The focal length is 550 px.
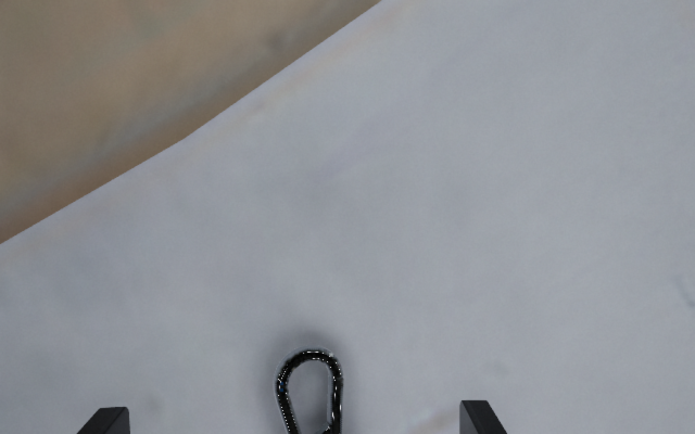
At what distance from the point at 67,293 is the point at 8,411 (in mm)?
47

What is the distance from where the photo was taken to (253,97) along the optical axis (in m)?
0.17

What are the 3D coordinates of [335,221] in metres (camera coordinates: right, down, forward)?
(-0.004, 0.002, 0.180)

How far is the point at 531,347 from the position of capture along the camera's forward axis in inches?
7.36

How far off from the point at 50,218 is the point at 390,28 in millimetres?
125

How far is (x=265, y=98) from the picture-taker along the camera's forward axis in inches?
6.89

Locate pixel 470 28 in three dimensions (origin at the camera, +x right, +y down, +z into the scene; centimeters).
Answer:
(3.9, -6.0, 17.4)

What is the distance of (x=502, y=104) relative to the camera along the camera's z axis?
177 mm

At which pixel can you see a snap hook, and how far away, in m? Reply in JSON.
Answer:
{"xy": [326, 358], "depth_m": 0.178}

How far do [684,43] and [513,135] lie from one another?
0.201 ft

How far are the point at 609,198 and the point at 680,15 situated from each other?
0.201 ft

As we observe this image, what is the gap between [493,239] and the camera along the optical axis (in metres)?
0.18

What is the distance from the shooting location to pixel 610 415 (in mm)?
191

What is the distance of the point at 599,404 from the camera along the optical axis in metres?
0.19

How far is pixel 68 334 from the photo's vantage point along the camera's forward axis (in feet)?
0.60
